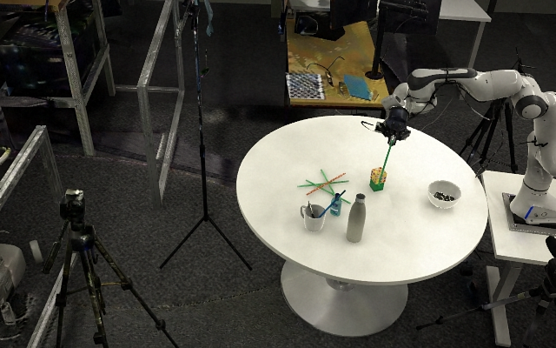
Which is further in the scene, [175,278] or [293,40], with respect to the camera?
[293,40]

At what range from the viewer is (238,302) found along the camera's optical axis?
10.240ft

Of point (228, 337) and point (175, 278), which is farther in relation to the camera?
point (175, 278)

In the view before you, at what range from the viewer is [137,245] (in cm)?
341.1

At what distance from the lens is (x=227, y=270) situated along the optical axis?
3293 millimetres

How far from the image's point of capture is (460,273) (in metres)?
3.34

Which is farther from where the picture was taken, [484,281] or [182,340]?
[484,281]

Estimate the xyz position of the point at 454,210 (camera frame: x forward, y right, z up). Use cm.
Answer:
(266.7, 82.0, -16.7)

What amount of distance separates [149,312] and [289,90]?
5.229 feet

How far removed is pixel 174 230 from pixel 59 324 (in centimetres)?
128.8

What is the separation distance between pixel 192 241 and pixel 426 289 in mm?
1392

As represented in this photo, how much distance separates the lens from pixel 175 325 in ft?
9.81

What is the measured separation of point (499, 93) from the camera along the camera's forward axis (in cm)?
219.8

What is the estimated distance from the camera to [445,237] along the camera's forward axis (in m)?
2.53

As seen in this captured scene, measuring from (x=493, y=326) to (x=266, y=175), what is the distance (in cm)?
146.9

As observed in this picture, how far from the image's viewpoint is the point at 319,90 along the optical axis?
3.44 metres

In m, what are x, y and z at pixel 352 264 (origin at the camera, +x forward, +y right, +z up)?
(2.384, 0.308, -0.376)
